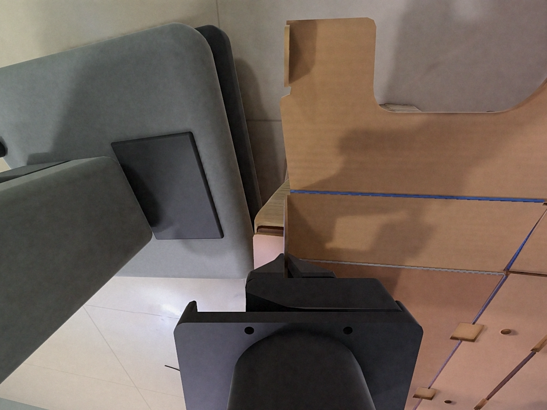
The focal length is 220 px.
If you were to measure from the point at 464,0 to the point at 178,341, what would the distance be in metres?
0.58

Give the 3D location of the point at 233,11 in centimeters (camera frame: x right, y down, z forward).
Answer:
(-7.4, -36.1, 41.0)

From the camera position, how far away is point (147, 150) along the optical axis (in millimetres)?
355

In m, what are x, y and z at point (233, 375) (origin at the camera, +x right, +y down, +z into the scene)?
(-0.017, 0.071, 0.092)

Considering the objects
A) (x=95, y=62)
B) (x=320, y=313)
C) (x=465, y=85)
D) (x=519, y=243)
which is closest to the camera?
(x=320, y=313)

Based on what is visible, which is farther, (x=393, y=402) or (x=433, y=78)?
(x=433, y=78)

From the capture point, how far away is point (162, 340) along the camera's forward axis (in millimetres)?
1051

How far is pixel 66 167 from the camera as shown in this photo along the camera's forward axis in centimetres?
29.9

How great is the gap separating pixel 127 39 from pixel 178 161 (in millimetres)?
171

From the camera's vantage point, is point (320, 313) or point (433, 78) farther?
point (433, 78)

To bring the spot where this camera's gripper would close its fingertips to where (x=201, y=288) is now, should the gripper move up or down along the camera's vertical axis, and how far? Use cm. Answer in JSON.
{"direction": "down", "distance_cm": 25.8}

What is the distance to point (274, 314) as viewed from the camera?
0.302 feet

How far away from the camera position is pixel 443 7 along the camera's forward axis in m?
0.36

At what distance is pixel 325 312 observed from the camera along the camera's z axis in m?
0.09

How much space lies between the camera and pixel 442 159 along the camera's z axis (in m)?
0.19

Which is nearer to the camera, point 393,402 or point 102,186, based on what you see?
point 393,402

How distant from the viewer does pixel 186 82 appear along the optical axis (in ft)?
1.00

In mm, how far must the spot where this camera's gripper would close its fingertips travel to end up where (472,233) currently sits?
195

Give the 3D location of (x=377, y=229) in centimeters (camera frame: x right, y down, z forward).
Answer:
(11.0, 2.6, 23.3)

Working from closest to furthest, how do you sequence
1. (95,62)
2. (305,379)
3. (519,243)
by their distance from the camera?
(305,379), (519,243), (95,62)

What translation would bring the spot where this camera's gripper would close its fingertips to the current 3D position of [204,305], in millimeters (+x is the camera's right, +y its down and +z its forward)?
(-280, 345, 667)

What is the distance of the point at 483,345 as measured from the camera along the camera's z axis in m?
0.30

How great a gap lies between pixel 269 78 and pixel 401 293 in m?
0.44

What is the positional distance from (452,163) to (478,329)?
0.25 metres

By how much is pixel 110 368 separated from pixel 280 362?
6.002 feet

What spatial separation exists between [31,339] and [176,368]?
1.21m

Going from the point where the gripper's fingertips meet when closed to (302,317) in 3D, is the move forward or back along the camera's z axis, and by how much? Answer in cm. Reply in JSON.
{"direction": "back", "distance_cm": 10.4}
